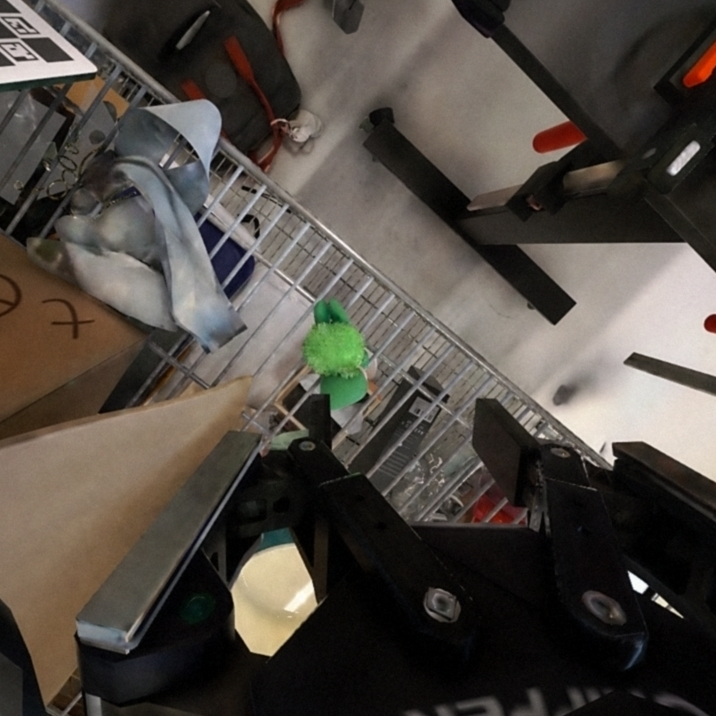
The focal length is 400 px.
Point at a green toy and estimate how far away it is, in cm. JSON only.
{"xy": [338, 366], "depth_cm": 27.6}
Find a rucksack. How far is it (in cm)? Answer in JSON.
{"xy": [192, 27], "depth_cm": 76.4}
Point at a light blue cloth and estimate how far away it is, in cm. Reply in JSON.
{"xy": [178, 249], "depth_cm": 26.5}
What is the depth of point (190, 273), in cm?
27.3
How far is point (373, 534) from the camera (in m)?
0.08
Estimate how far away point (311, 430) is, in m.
0.13
